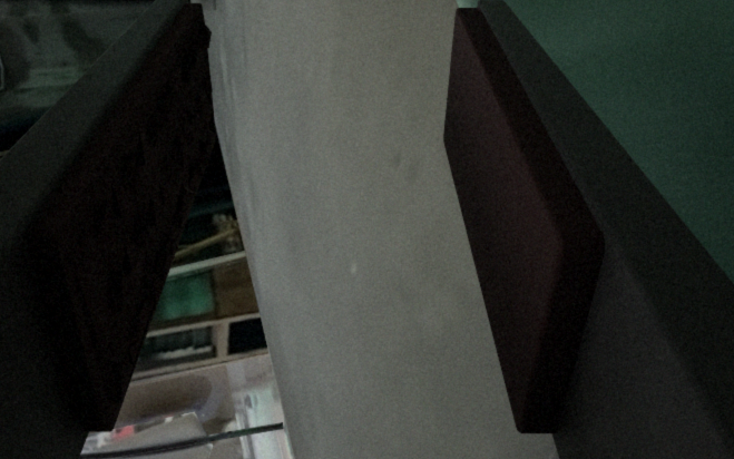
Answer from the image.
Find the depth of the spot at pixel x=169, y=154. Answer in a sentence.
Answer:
The distance from the camera to the spot at pixel x=169, y=154 is 73 mm.
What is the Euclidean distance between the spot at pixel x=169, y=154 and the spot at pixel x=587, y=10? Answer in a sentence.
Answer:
In the real scene, the spot at pixel x=169, y=154 and the spot at pixel x=587, y=10 are separated by 90 mm, point to point.
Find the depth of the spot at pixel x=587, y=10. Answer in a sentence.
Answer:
The spot at pixel x=587, y=10 has a depth from the camera of 130 mm.
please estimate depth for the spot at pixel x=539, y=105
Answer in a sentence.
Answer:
The spot at pixel x=539, y=105 is at a depth of 63 mm.
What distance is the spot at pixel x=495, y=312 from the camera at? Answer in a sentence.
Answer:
The distance between the lens and the spot at pixel x=495, y=312 is 65 mm.
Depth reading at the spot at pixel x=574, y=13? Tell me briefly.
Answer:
The spot at pixel x=574, y=13 sits 135 mm from the camera.
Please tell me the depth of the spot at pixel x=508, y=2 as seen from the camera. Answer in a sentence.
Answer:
Looking through the camera, the spot at pixel x=508, y=2 is about 158 mm away.
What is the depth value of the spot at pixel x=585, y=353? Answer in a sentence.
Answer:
Along the camera's viewing axis, the spot at pixel x=585, y=353 is 49 mm out.
